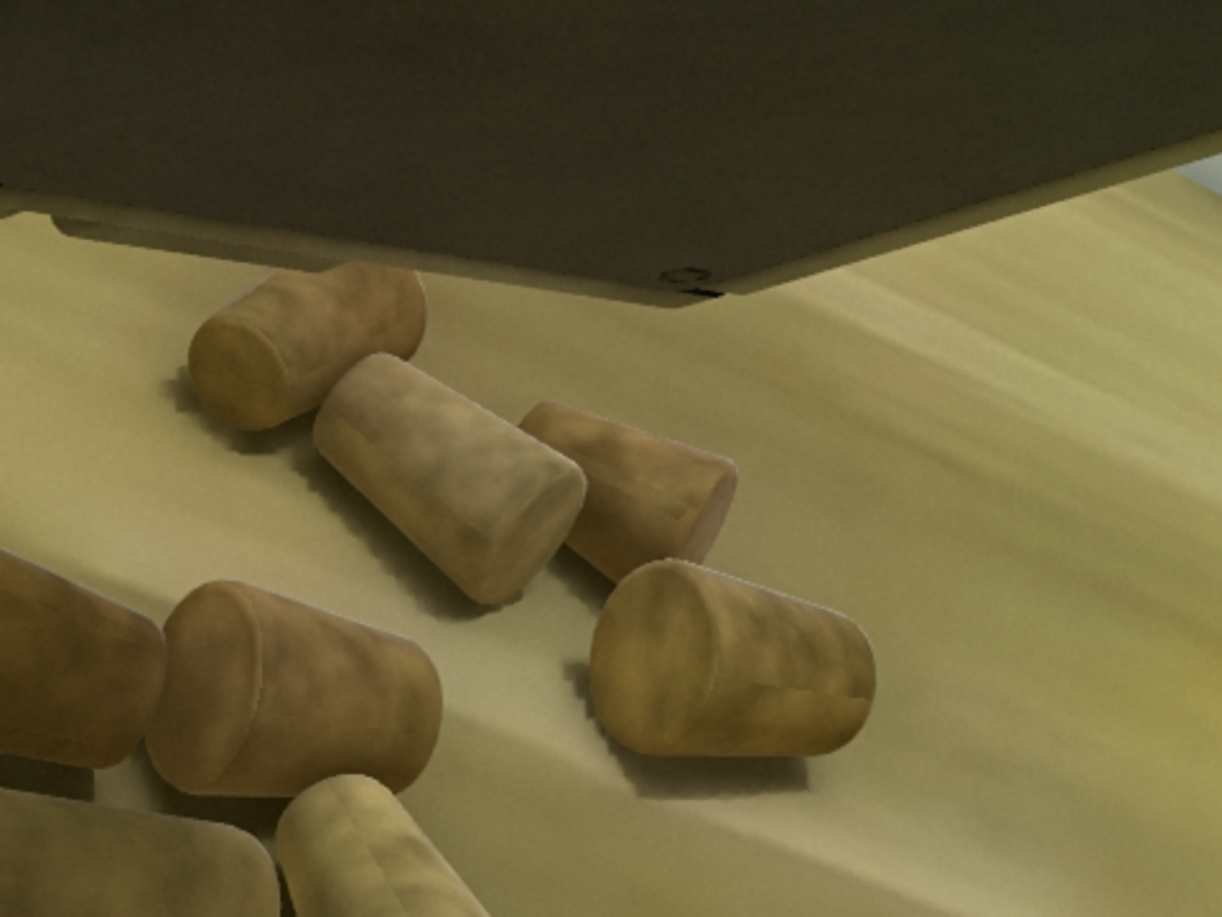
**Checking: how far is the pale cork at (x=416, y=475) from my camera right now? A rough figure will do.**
35 cm

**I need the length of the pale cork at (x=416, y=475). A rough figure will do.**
3 cm

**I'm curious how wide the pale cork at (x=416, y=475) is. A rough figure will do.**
2 cm

